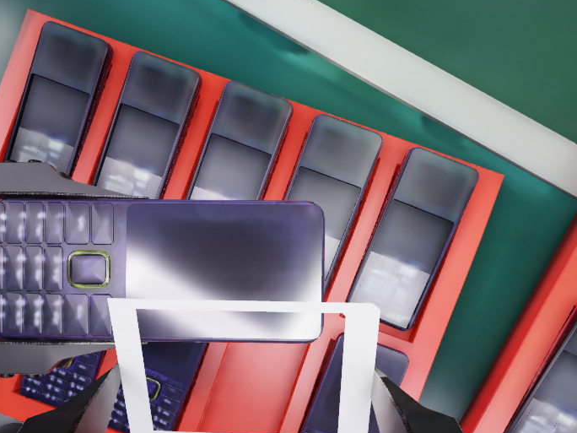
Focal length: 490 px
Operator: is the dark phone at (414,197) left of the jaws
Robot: no
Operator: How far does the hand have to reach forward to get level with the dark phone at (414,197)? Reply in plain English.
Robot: Around 223mm forward.
